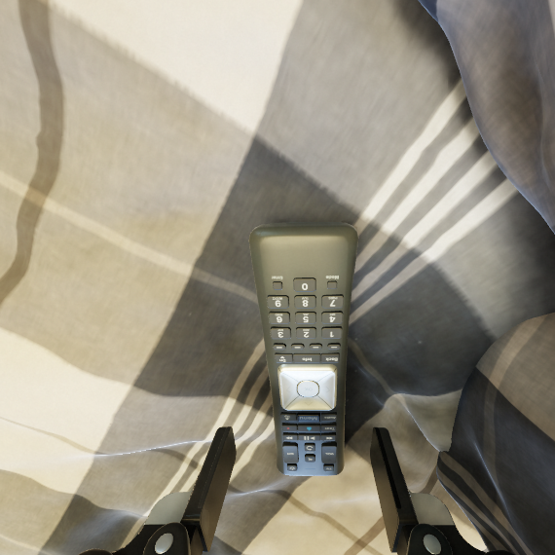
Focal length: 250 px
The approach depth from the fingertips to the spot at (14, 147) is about 0.038 m.
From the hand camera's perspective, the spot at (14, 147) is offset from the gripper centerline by 0.128 m up.
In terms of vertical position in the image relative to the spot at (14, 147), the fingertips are further down.
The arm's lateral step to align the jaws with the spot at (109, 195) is 0.089 m to the left.
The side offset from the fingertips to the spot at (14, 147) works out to 0.127 m to the left.
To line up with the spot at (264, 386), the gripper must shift left.
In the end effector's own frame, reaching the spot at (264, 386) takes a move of 0.029 m to the left, 0.015 m down and 0.050 m forward.
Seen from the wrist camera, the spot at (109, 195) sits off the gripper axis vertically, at 0.109 m up.
